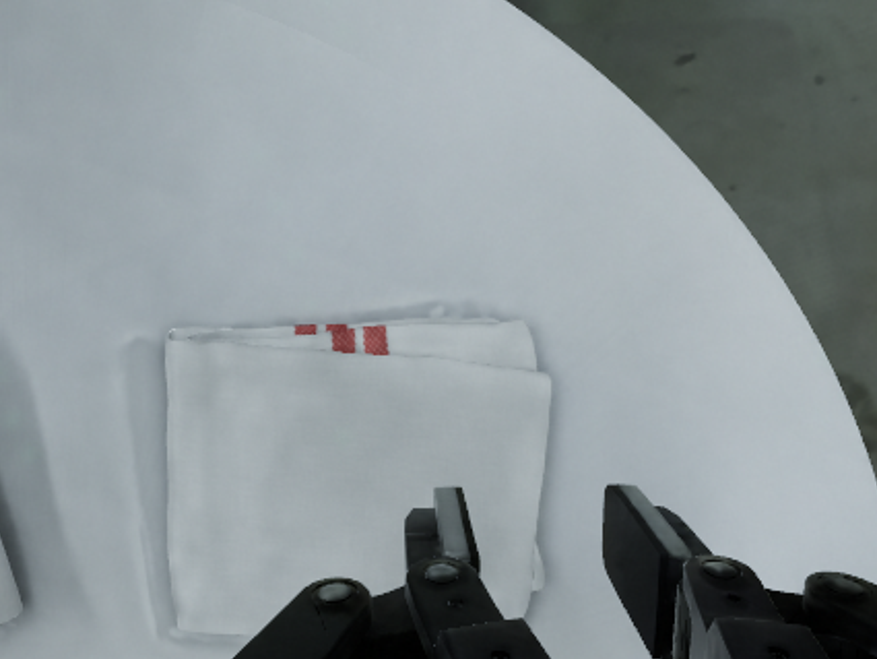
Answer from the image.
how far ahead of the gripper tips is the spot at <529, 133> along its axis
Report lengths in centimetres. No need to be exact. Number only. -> 16
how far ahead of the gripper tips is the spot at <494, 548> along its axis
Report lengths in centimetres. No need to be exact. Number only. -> 15
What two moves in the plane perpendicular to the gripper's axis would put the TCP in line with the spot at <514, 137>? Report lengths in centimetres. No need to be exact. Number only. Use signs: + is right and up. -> +2, +10
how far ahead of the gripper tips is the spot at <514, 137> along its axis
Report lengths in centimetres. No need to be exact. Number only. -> 16
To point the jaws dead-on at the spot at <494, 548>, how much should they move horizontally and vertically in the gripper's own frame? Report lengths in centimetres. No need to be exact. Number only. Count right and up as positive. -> +2, -8
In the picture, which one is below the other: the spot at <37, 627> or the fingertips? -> the spot at <37, 627>
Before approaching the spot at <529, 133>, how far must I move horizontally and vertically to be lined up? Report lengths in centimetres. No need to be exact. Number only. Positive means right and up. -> +3, +11
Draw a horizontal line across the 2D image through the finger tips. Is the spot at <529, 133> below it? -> no
